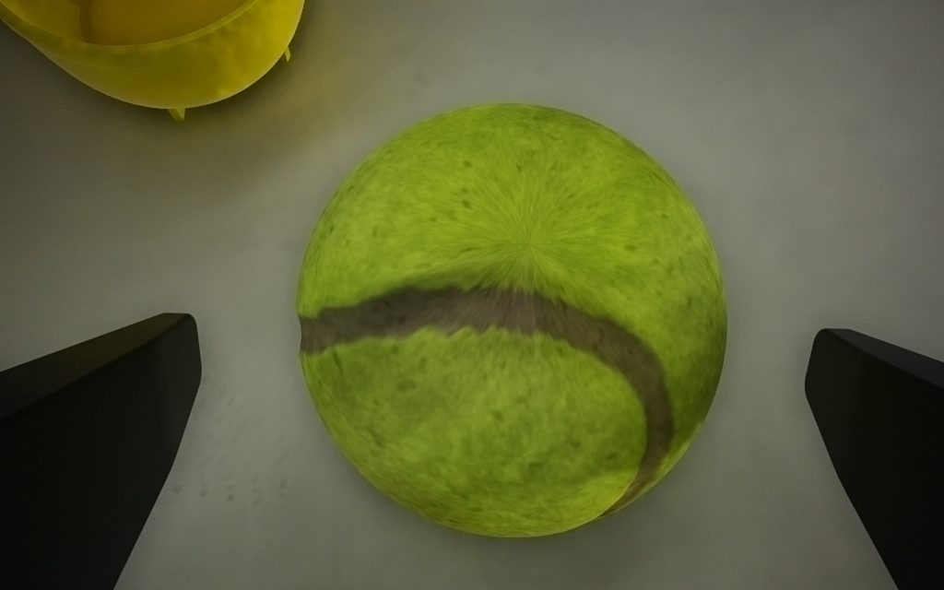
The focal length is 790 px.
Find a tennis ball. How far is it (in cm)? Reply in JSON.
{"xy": [578, 321], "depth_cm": 8.9}
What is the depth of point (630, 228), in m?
0.093
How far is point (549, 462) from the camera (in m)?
0.093
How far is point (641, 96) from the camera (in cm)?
16.7
